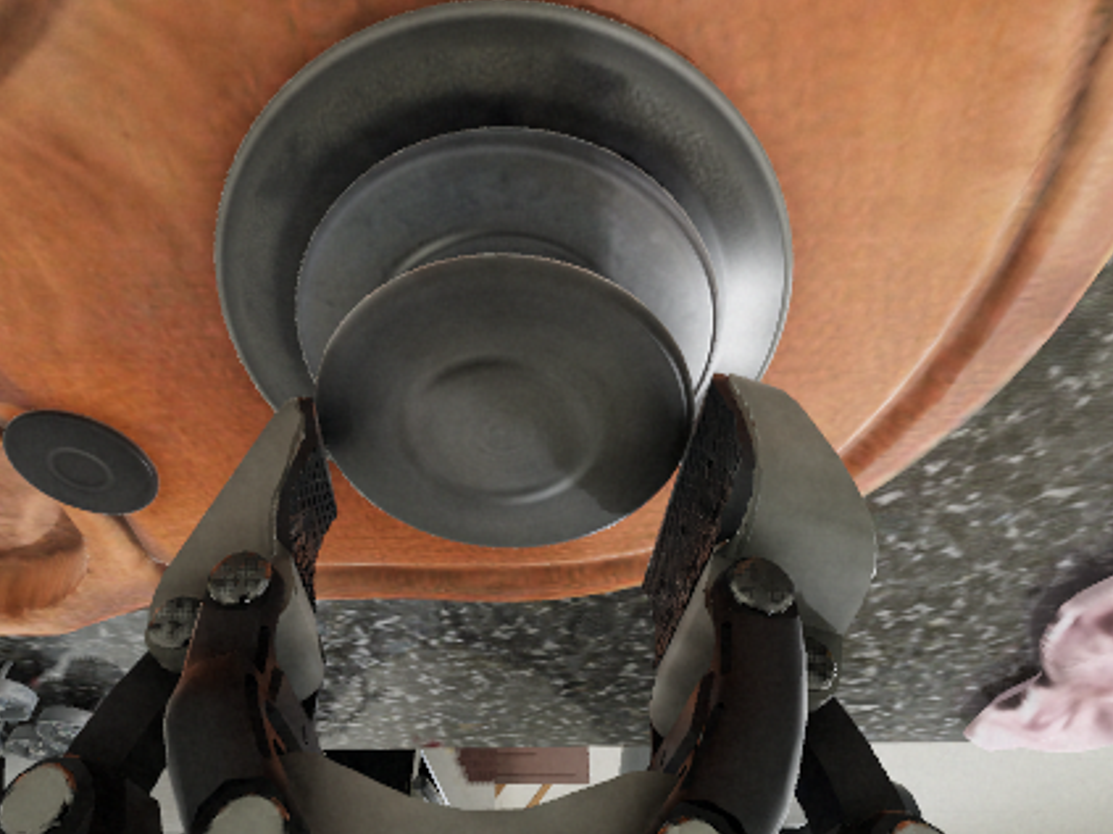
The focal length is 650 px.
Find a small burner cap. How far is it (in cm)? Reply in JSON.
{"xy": [467, 403], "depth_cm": 12.6}
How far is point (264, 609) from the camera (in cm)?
8.3
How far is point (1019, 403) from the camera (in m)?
0.234
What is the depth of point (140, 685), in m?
0.089
